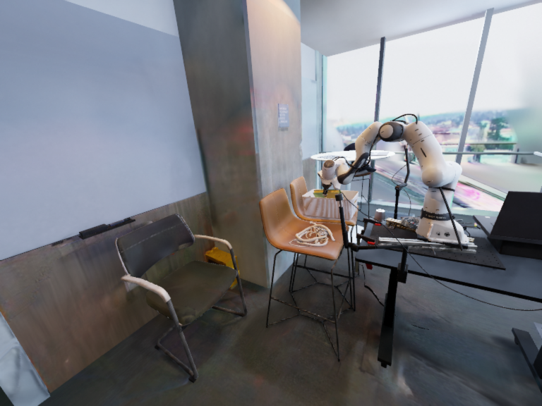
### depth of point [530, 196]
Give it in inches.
34.9 inches.

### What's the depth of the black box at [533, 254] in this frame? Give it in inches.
39.3 inches.

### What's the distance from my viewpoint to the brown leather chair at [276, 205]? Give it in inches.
58.3 inches.

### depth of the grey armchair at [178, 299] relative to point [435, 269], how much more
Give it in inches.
12.3 inches.

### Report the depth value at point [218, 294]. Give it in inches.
53.1 inches.

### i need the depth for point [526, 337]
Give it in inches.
51.0 inches.

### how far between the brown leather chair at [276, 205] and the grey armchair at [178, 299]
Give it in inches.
33.3 inches.

